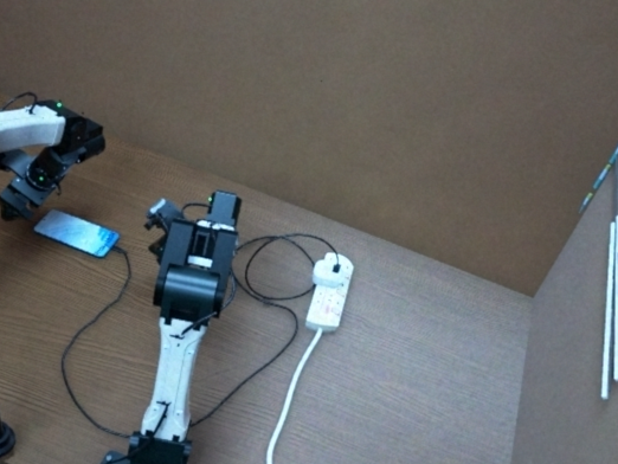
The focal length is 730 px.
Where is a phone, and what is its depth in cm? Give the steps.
Location: (90, 240)
Opposite edges: (41, 220), (111, 247)
Apparent size = sqrt((111 - 41)**2 + (247 - 220)**2) = 75 px
Physical size ~ 15.7 cm
Distance = focal length * physical size / apparent size = 730 * 15.7 / 75 = 152.8 cm
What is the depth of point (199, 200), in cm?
166.9
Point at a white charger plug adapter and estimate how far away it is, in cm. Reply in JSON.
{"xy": [324, 277], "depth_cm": 151.5}
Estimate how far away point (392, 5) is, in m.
1.351
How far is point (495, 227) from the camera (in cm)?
160.1
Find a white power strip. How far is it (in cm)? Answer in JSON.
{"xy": [330, 315], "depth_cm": 148.5}
